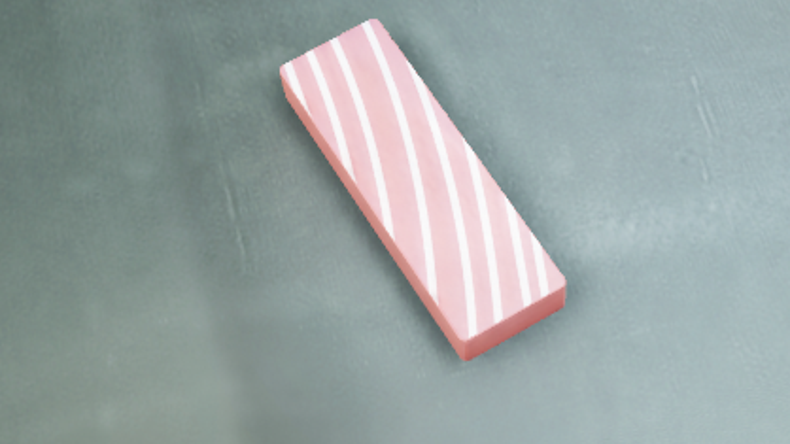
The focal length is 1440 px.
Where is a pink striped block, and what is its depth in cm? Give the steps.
Position in the image: (494, 295)
Endpoints: (369, 222), (474, 151)
Size in the image = sqrt((474 - 369)^2 + (222 - 151)^2) = 127 px
Actual size ≈ 2.6 cm
Depth = focal length * actual size / size in the image = 1440 * 2.6 / 127 = 29.5 cm
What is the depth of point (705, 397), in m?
0.29
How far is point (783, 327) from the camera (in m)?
0.29
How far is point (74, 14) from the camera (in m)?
0.32
